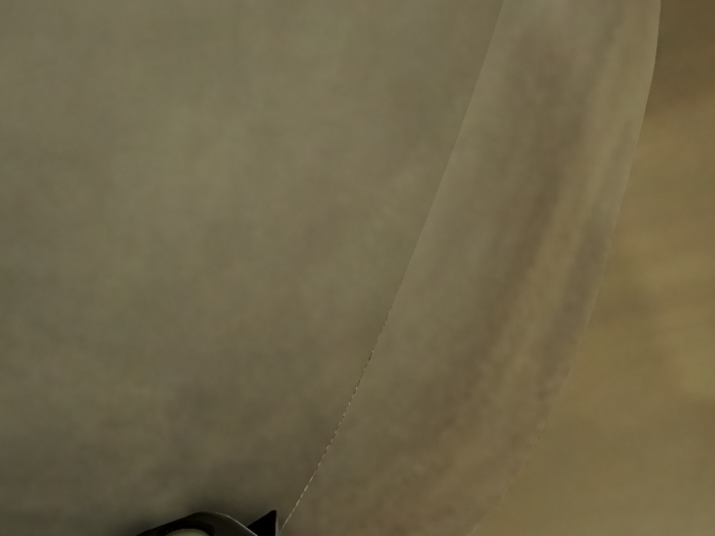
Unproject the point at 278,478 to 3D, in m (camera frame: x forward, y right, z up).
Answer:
(0.123, -0.008, -0.020)

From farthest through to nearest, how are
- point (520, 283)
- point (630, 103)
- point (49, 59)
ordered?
point (630, 103), point (520, 283), point (49, 59)

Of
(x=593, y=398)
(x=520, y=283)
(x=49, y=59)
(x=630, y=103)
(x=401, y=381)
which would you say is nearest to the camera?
(x=49, y=59)

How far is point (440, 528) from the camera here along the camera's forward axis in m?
0.178

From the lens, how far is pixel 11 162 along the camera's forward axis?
104 mm

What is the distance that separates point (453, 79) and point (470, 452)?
2.08 inches

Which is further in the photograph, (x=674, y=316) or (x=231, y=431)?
(x=674, y=316)

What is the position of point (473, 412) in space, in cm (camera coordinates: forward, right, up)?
(15.4, 1.4, -1.7)

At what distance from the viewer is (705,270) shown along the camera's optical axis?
0.881m

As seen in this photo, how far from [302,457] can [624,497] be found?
2.321 ft

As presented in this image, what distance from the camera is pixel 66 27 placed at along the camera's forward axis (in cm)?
10.7

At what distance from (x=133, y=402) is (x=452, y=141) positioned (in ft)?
0.152

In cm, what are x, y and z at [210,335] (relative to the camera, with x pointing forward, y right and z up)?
(11.5, -1.3, -0.6)

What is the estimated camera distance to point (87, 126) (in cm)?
10.8

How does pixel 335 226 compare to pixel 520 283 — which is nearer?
pixel 335 226

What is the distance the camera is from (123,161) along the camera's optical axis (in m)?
0.110

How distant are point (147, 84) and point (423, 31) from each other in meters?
0.034

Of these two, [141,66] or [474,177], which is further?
[474,177]

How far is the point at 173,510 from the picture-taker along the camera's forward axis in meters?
0.116

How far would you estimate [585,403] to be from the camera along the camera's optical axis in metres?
0.840

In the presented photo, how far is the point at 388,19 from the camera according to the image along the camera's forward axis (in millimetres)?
129

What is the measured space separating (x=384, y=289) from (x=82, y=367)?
34mm

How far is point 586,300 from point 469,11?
0.257 feet
